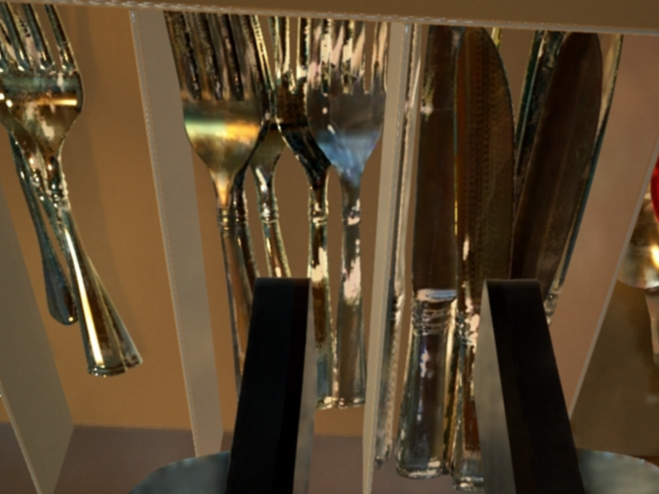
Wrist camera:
- Can you tell how far the point at x=420, y=331 is from the camera?
- ~33.6 cm
- Please estimate how far the dinner fork at pixel x=232, y=144 lies from the point at x=481, y=279.
- ~9.9 cm
- Estimate the distance from the camera to the dinner fork at pixel x=232, y=144.
- ~29.3 cm
- What distance is the small fork at pixel x=58, y=92 from the camera at?
- ~28.6 cm
- how far away is the point at x=504, y=87 from the table knife at pixel x=532, y=245
- ~7.1 cm
